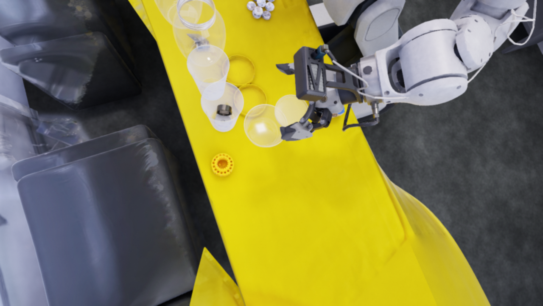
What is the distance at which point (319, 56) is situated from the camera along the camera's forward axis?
34.7 cm

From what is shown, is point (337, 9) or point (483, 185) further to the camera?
point (483, 185)

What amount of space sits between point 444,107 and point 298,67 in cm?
176.6

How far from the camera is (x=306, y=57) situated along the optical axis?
342 millimetres

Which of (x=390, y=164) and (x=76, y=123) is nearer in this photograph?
(x=76, y=123)

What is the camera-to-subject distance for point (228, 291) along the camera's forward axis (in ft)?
2.061

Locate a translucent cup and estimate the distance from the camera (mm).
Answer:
[207,72], 654 mm

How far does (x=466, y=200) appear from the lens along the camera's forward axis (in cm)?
162.4

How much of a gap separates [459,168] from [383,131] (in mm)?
547

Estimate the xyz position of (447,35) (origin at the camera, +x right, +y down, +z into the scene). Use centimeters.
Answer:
(23.3, -15.5, 34.8)

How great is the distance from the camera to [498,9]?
0.492 metres

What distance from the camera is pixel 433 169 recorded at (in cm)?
162.4

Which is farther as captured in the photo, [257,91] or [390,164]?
[390,164]

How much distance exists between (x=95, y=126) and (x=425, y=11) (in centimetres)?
221.0

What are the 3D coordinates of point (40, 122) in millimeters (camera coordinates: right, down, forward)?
(-1147, -151, 1307)

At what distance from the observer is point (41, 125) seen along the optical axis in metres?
1.305

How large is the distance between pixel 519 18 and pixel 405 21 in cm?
152.5

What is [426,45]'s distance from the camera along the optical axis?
0.353 metres
